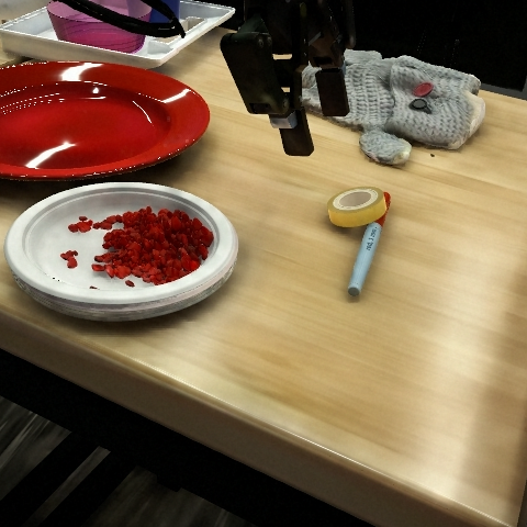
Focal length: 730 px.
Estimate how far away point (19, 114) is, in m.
0.704
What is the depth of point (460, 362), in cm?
46.0
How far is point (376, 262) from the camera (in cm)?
54.6
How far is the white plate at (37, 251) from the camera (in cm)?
48.5
